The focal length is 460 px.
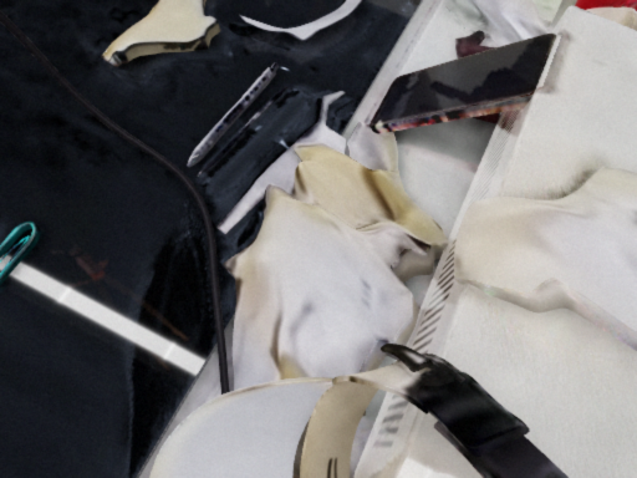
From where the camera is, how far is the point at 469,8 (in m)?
0.520

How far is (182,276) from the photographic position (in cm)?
36.2

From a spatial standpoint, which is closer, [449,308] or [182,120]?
[449,308]

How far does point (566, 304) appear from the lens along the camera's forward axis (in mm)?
261

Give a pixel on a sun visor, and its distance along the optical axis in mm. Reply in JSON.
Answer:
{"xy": [488, 442], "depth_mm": 169}

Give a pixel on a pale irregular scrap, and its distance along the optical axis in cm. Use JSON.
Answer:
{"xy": [275, 171], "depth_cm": 40.5}

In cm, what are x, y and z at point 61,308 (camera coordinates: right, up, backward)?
(-19.1, -5.1, -34.3)

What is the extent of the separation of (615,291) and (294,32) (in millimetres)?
361

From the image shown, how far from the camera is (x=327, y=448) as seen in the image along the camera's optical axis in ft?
0.900

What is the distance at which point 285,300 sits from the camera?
13.53 inches

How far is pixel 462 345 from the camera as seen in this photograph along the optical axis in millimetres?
250

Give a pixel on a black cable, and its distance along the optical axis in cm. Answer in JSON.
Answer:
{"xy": [101, 118], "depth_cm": 38.0}

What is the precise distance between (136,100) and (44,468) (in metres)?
0.305

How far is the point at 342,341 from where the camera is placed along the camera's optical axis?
1.118 ft

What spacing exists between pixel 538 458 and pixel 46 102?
456mm

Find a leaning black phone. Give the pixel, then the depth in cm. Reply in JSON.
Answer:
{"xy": [443, 97], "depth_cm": 39.7}

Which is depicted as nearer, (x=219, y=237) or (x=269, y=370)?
(x=269, y=370)

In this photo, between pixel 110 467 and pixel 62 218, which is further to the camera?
pixel 62 218

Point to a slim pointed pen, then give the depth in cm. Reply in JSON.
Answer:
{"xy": [227, 123], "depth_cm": 41.2}

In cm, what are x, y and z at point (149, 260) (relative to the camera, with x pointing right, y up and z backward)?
(-13.3, -1.7, -36.4)

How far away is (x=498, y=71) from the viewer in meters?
0.374

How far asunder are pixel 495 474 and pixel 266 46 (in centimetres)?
42.6
